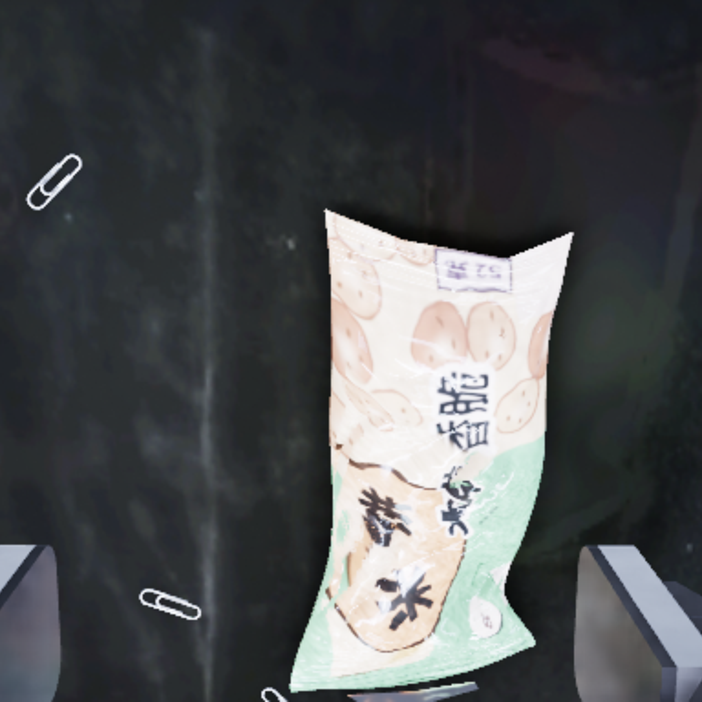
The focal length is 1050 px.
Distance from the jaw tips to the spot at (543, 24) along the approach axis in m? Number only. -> 0.279
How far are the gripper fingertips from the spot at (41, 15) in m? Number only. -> 0.314
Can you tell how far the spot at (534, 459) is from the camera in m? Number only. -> 0.414
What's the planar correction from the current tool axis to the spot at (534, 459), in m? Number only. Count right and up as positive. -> [0.080, -0.058]
